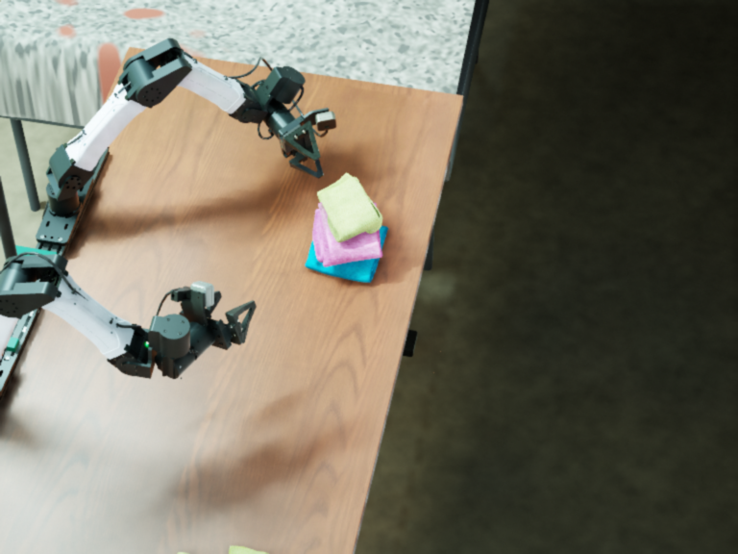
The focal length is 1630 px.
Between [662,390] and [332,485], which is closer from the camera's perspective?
[332,485]

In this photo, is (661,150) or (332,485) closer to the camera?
(332,485)

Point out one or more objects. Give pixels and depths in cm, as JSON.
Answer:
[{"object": "purple folded cloth", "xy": [345, 252], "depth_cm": 335.2}, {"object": "green folded cloth", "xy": [348, 211], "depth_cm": 337.7}]

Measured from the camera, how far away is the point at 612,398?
411.4 centimetres

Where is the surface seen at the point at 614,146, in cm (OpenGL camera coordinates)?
(70.4, 37.3, -467.8)

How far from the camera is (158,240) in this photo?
346.5cm

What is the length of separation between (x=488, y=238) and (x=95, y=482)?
1.69m

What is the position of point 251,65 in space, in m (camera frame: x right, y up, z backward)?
(-0.275, 0.492, -3.811)

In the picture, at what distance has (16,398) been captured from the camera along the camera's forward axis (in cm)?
320.3

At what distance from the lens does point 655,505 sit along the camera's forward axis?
391.5 cm

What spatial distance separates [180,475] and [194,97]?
3.355 feet

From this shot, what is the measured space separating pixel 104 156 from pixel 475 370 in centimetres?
114.6

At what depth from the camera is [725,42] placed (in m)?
4.96

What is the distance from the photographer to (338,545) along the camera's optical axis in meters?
3.00

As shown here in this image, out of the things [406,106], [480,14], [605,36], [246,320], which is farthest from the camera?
[605,36]

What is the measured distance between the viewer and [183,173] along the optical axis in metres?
3.59

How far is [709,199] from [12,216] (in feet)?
6.34

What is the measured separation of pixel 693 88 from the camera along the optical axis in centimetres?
483.0
